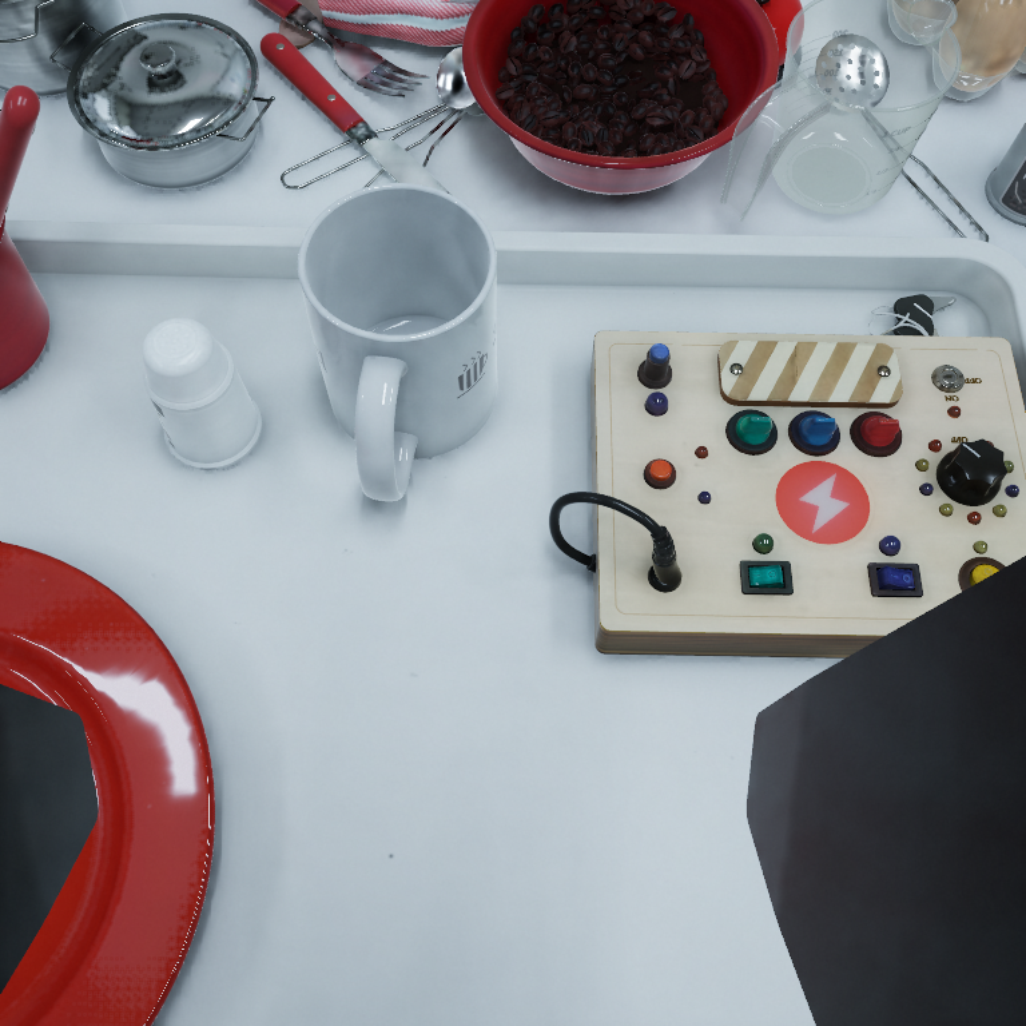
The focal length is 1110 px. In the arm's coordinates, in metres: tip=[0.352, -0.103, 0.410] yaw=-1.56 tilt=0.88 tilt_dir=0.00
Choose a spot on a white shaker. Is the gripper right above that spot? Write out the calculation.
White shaker: at (211, 410)
Where the gripper would land: (485, 989)
Offset right in the picture ≈ -0.120 m
Offset up in the picture ≈ 0.228 m
Picture right, in the arm's axes = (cos(yaw), sin(yaw)) = (cos(-1.56), sin(-1.56)) = (0.011, -1.000)
Picture up, in the arm's axes = (-sin(yaw), cos(yaw)) = (1.000, 0.011)
Move = offset right × picture right + offset up × picture up = -0.120 × (0.011, -1.000) + 0.228 × (1.000, 0.011) = (0.227, 0.123) m
New position = tip + move = (0.352, -0.103) + (0.227, 0.123) = (0.579, 0.020) m
Length of the move = √(0.227² + 0.123²) = 0.258 m
Lined up (within 0.02 m)? 0.258 ≥ 0.02, so no
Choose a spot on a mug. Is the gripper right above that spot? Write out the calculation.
Mug: at (416, 257)
Where the gripper would land: (485, 989)
Offset right in the picture ≈ -0.033 m
Offset up in the picture ≈ 0.305 m
Picture right, in the arm's axes = (cos(yaw), sin(yaw)) = (cos(-1.56), sin(-1.56)) = (0.011, -1.000)
Picture up, in the arm's axes = (-sin(yaw), cos(yaw)) = (1.000, 0.011)
Move = offset right × picture right + offset up × picture up = -0.033 × (0.011, -1.000) + 0.305 × (1.000, 0.011) = (0.305, 0.036) m
New position = tip + move = (0.352, -0.103) + (0.305, 0.036) = (0.657, -0.067) m
Length of the move = √(0.305² + 0.036²) = 0.307 m
Lined up (within 0.02 m)? 0.307 ≥ 0.02, so no
